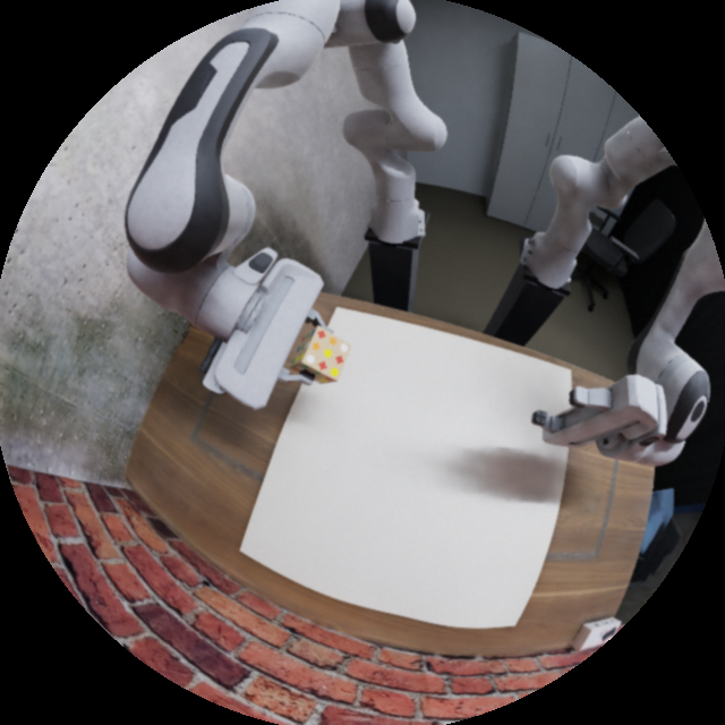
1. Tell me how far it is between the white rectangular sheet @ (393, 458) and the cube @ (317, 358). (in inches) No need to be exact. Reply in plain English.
The distance separating the white rectangular sheet @ (393, 458) and the cube @ (317, 358) is roughly 10 in.
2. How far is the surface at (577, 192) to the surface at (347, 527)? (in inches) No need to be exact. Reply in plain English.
Straight-line distance, the surface at (577, 192) to the surface at (347, 527): 33 in.
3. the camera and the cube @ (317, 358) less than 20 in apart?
yep
